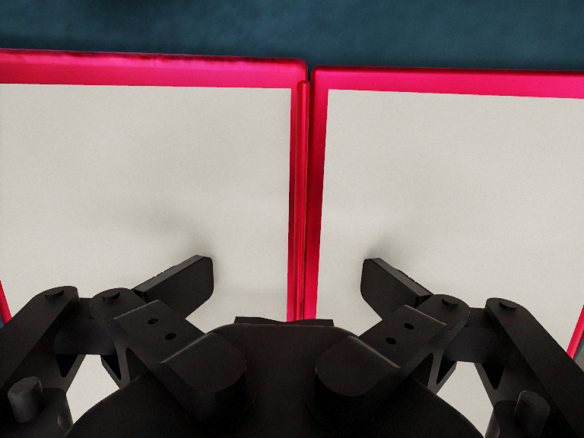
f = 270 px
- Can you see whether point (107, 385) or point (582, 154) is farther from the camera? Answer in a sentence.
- I'd go with point (107, 385).
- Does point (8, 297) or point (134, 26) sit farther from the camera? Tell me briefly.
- Point (8, 297).
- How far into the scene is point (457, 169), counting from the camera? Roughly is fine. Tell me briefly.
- Depth: 12 centimeters.
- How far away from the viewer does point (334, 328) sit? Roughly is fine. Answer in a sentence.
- It's roughly 8 centimeters from the lens.
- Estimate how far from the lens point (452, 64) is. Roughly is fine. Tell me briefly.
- About 12 centimeters from the camera.
